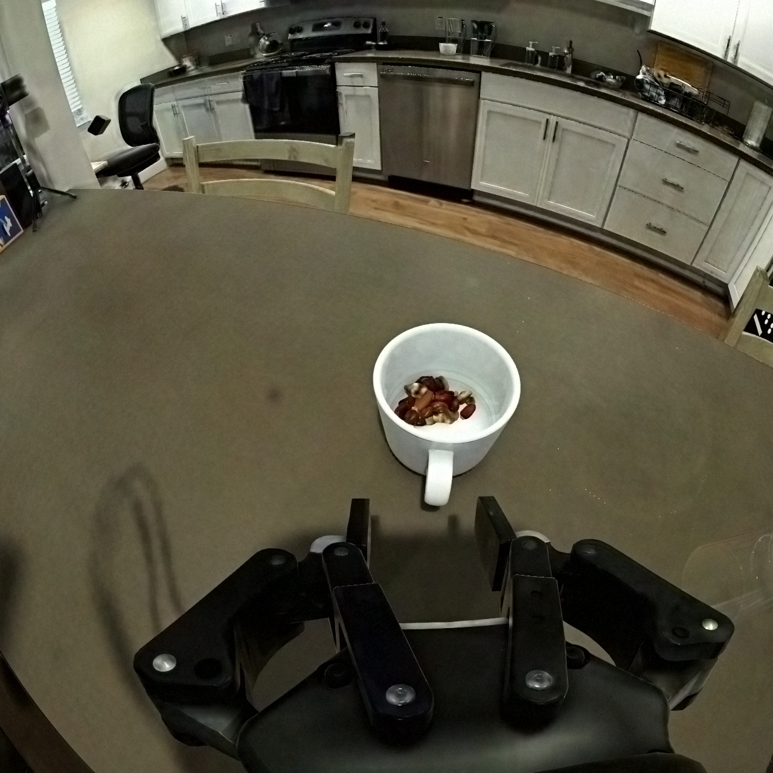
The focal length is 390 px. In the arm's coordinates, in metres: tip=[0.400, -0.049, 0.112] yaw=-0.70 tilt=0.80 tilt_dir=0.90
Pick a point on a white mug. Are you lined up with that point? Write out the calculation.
White mug: pixel (454, 352)
Going straight down, the gripper lands at: (413, 561)
Offset right in the picture: about 0.032 m
Offset up in the picture: about 0.134 m
Picture right, in the arm's axes = (cos(yaw), sin(yaw)) = (cos(-0.70), sin(-0.70)) = (0.765, -0.644)
Picture up, in the arm's axes = (-sin(yaw), cos(yaw)) = (0.644, 0.765)
Move = offset right * picture right + offset up * picture up = 0.032 * (0.765, -0.644) + 0.134 * (0.644, 0.765) = (0.111, 0.082) m
Target = tip + move = (0.400, -0.049) + (0.111, 0.082) = (0.511, 0.033) m
Length of the move = sqrt(0.111^2 + 0.082^2) = 0.138 m
Lined up (within 0.02 m)? 0.138 >= 0.02, so no
